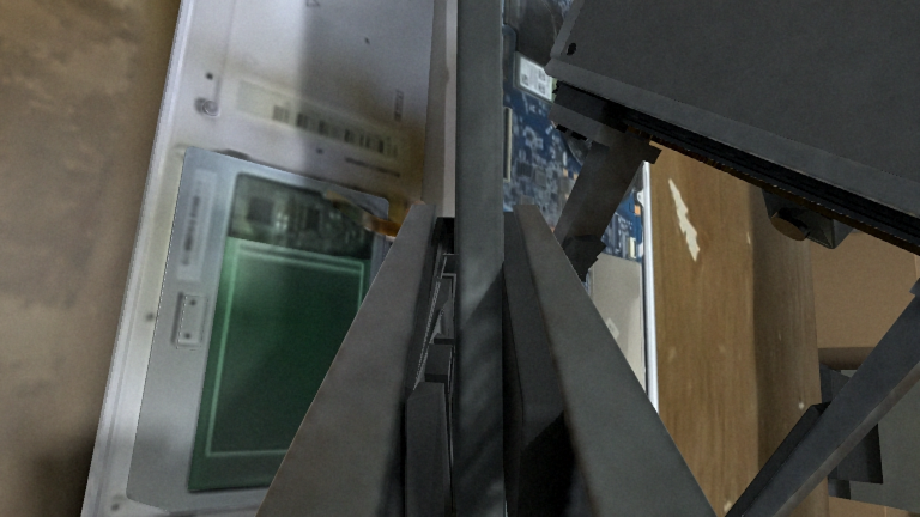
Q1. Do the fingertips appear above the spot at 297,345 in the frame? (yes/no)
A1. Yes.

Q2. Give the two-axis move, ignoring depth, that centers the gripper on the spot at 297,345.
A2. 54 mm left, 54 mm down.

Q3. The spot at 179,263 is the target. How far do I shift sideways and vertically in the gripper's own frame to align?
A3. 82 mm left, 24 mm down.

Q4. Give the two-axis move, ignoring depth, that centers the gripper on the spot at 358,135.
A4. 40 mm left, 1 mm up.

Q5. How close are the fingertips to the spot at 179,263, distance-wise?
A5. 101 mm.

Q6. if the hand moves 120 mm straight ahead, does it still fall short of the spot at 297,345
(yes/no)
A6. No.

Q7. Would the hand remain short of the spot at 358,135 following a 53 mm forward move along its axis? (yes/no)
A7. Yes.

